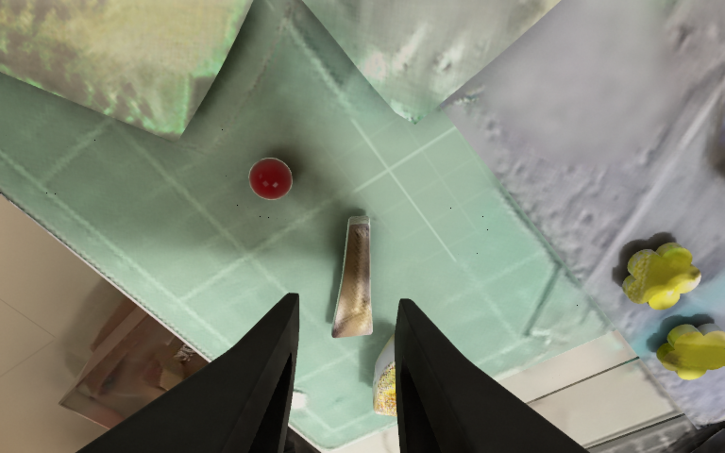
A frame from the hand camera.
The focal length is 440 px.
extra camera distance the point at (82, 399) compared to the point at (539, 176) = 94.7 centimetres
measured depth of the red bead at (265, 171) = 10.6 centimetres
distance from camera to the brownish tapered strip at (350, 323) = 13.6 centimetres
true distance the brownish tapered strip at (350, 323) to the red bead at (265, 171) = 5.6 centimetres
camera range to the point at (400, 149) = 11.3 centimetres
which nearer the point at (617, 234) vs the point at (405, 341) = the point at (405, 341)
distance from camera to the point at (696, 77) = 10.2 centimetres
